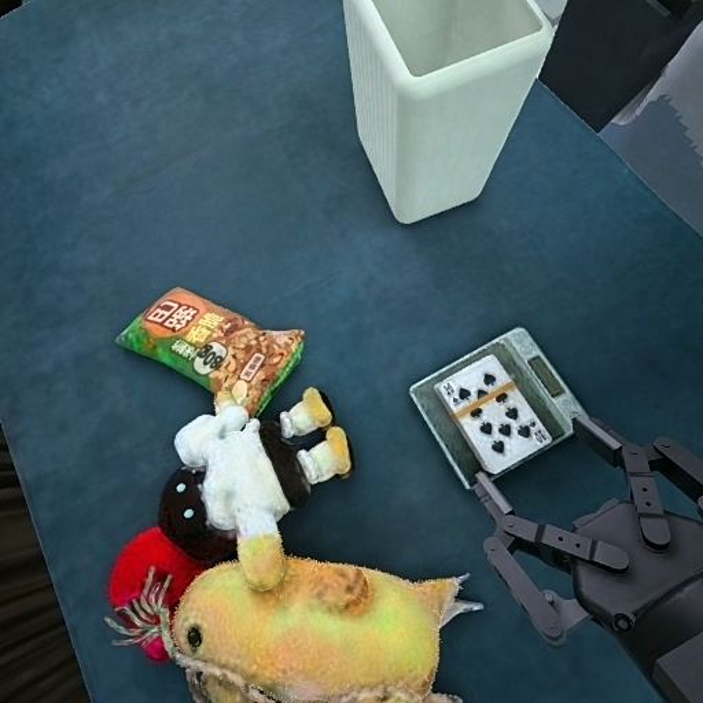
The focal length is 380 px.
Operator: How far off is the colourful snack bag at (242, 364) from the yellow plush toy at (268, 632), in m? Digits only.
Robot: 0.216
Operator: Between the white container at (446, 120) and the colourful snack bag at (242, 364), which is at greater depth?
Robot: colourful snack bag
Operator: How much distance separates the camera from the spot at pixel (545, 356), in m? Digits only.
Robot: 0.368
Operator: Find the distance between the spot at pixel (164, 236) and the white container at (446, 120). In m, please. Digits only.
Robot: 0.334
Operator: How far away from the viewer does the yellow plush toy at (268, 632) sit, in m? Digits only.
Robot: 0.263
